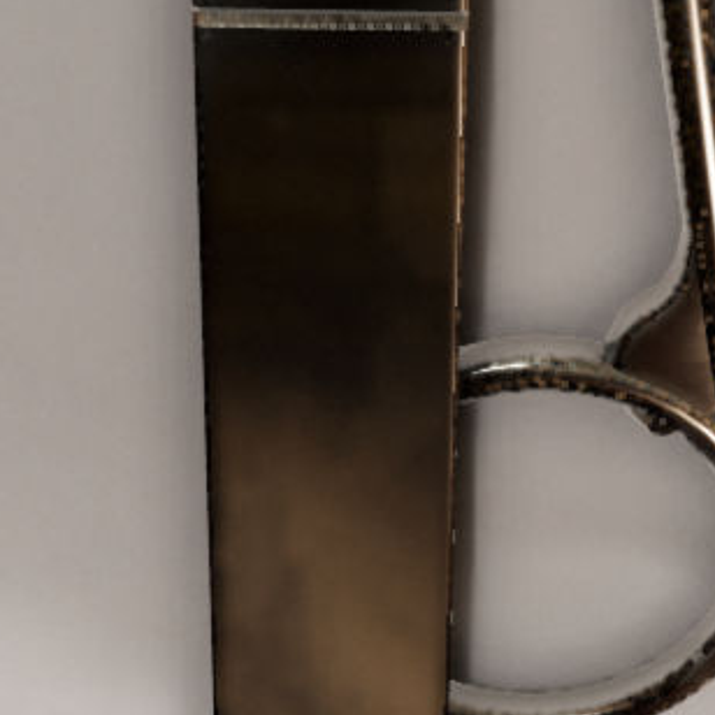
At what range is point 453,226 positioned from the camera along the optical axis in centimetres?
8.4

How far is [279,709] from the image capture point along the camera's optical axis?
0.102 meters

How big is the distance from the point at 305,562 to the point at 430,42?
28 mm

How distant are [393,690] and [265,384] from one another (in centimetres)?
2.0

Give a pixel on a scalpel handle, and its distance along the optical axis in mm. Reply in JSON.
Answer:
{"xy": [328, 488], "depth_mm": 93}

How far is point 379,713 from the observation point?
0.102 meters

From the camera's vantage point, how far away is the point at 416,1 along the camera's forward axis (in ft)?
0.257

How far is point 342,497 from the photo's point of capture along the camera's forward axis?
9.4 cm

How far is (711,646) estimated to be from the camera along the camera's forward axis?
10.3 cm

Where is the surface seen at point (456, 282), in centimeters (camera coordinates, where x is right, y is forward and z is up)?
(0.4, 8.6, 0.3)

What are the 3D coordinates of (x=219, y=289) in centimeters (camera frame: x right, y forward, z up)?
(-0.6, 8.6, 0.3)

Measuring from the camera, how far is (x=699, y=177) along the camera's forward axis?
0.086m

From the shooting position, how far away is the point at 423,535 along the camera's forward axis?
9.5 centimetres
